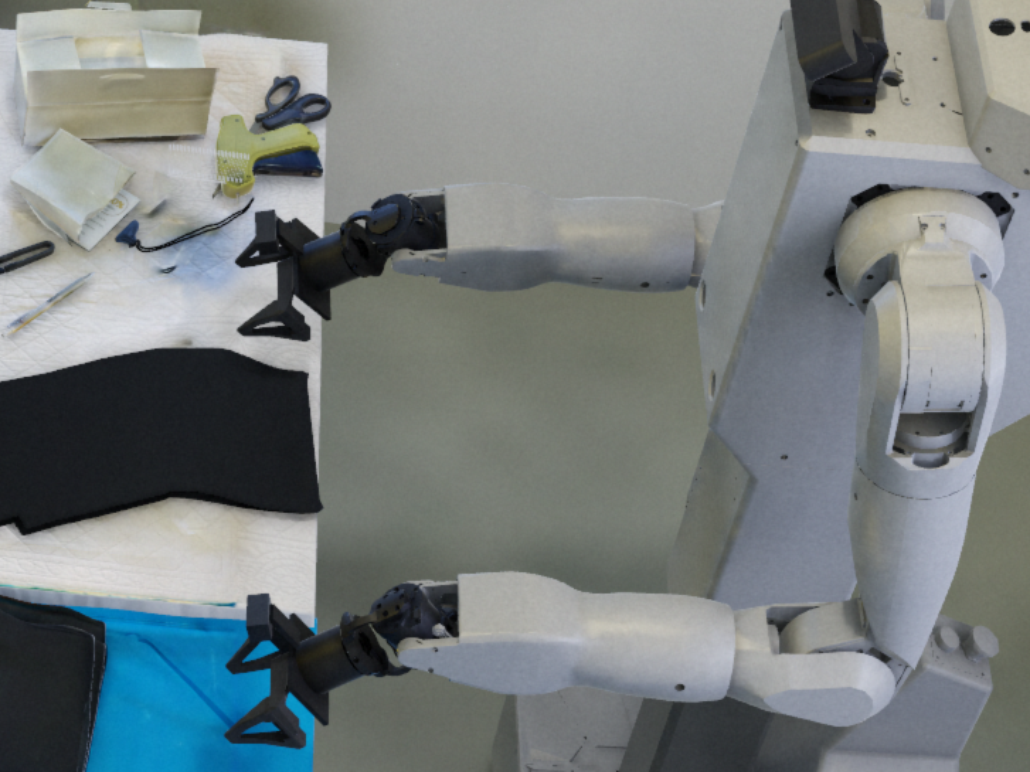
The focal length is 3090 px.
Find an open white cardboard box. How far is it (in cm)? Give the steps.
Position in the image: (53, 81)
Edges: (14, 77), (203, 63)
Apparent span = √((203 - 14)² + (77 - 63)²) = 190 px
True span ≈ 22.9 cm
Depth = focal length · true span / apparent span = 3090 · 22.9 / 190 = 372.4 cm
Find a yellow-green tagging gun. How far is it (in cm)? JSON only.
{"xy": [235, 153], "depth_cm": 373.0}
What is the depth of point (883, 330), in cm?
277.5
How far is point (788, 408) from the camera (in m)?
3.09
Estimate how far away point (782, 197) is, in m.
2.85
